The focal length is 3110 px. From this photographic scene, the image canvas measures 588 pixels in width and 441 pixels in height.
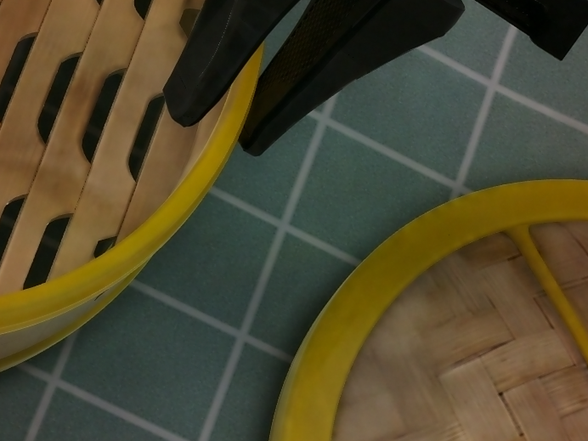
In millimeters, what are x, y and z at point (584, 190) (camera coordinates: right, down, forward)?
(90, -9, 966)

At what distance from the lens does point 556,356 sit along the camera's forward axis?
928 millimetres

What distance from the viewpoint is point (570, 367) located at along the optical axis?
0.93 metres

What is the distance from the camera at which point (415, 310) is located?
927 mm

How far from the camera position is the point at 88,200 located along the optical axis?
88.9 cm

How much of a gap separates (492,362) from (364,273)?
1.81 inches

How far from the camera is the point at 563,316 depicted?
3.068 feet

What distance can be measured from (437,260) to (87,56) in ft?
0.41

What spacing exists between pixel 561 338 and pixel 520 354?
1.6 centimetres

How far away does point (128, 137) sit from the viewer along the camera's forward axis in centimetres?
90.1

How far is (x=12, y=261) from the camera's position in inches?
34.41

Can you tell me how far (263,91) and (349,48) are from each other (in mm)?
37

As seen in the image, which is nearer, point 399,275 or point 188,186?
point 188,186

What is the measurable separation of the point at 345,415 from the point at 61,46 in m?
0.14

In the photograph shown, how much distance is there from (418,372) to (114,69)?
0.13 m

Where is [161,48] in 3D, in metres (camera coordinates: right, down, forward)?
(-0.039, -0.050, 0.916)

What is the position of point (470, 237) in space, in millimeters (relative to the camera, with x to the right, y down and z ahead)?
(53, 5, 944)

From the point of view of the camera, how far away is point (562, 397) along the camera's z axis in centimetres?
92.0

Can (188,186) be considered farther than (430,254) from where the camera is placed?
No

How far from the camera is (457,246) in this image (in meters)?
0.94

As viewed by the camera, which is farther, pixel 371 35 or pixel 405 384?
pixel 405 384
